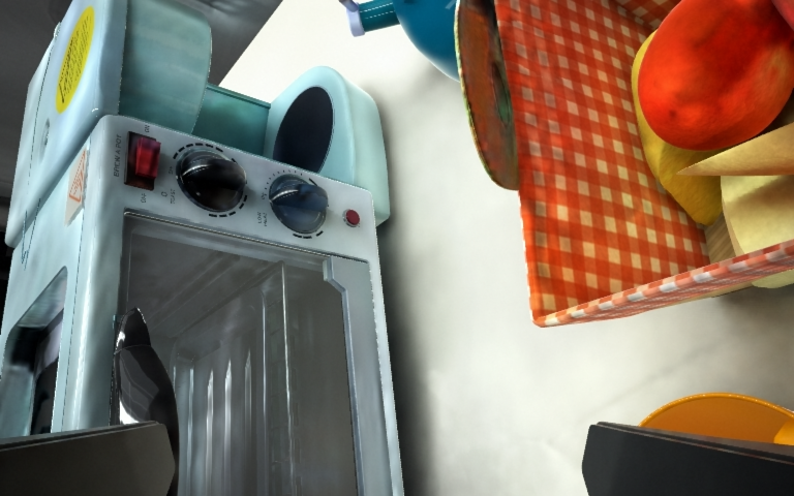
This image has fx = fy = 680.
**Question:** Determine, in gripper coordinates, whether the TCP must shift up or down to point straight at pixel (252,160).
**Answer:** Down.

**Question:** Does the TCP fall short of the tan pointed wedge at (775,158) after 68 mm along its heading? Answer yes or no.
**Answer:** Yes.

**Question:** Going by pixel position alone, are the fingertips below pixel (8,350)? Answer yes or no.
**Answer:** Yes.

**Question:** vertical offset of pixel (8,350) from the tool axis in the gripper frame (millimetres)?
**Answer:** 180 mm down.

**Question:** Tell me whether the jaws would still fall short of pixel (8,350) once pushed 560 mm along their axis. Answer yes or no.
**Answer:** No.

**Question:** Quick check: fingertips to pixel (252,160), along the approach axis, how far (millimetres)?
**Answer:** 281 mm.

